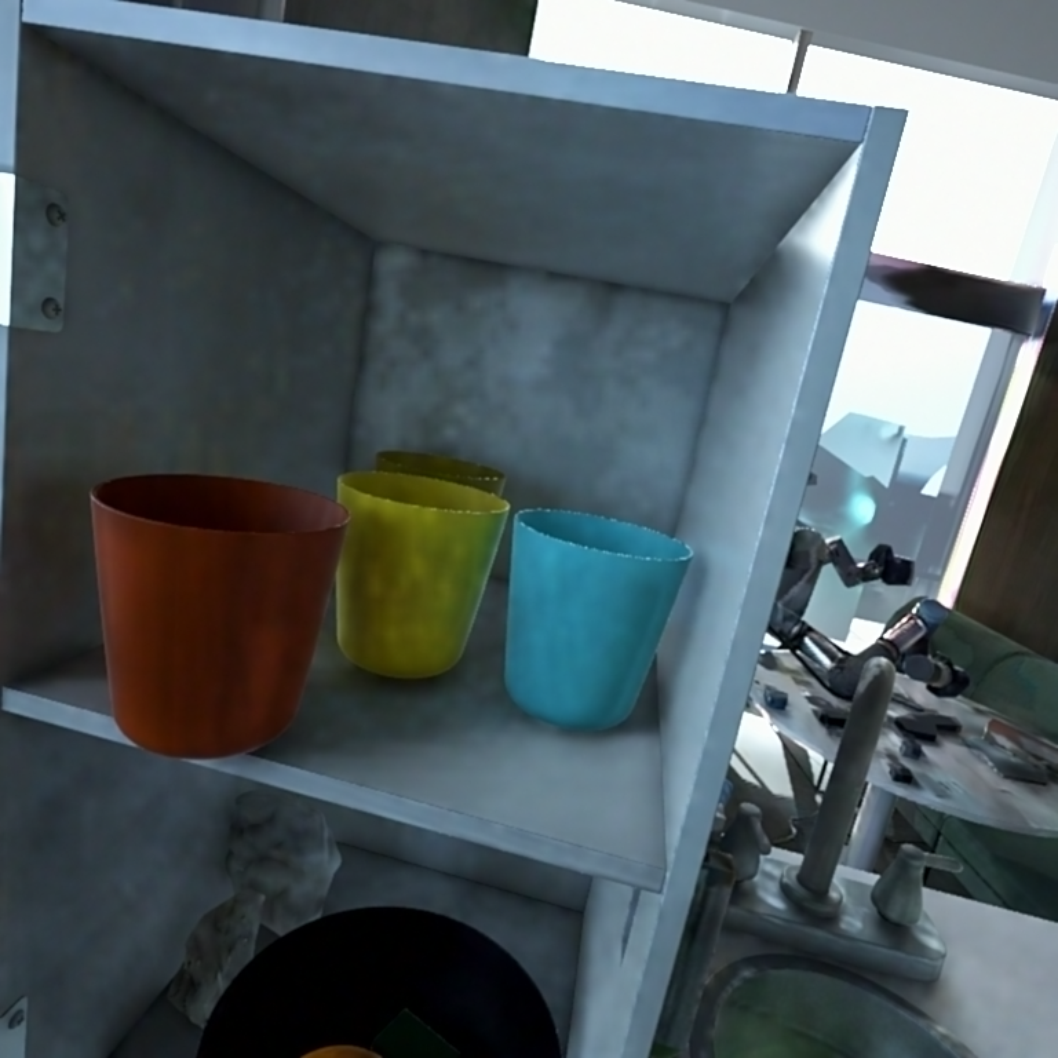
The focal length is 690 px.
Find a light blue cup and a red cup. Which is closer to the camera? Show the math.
Light blue cup: at (587, 597), depth ~ 26.7 cm
Red cup: at (175, 620), depth ~ 20.0 cm
Depths: 20.0 < 26.7
Closer: red cup
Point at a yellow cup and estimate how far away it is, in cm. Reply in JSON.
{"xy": [422, 546], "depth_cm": 28.3}
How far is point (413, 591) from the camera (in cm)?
28.9
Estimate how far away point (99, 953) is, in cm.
33.6
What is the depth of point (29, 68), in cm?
20.6
